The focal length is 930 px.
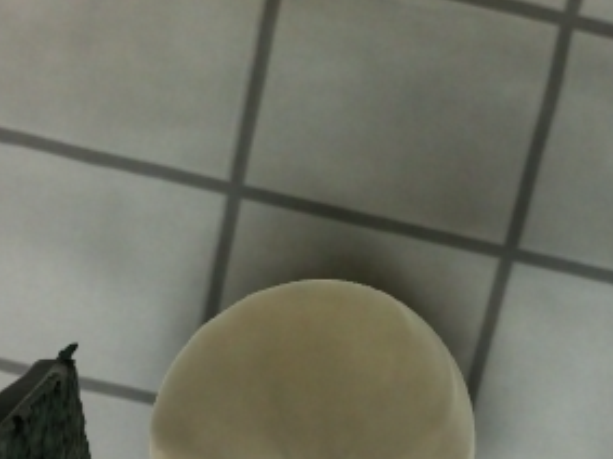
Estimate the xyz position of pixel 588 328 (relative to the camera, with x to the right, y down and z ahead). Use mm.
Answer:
(49, 17, 158)

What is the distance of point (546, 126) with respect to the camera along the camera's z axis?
153 millimetres

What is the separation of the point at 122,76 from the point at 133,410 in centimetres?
5.8

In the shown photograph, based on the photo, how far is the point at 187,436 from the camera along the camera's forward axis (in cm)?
13.3

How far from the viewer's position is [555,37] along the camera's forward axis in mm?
152

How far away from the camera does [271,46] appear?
6.05 inches

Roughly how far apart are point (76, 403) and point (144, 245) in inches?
1.68

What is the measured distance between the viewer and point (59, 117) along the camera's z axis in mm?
158

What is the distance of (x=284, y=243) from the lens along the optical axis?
0.160 metres

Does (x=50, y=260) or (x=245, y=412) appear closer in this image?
(x=245, y=412)

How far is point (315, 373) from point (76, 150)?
0.061 m

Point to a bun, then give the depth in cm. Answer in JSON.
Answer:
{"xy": [325, 408], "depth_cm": 12.4}

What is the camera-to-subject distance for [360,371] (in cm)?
12.7

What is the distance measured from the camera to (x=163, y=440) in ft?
0.448

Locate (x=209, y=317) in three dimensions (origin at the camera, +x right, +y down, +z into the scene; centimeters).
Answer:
(-1.7, 1.5, 16.2)

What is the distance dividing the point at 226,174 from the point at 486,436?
0.064 meters

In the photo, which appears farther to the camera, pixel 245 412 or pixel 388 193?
pixel 388 193
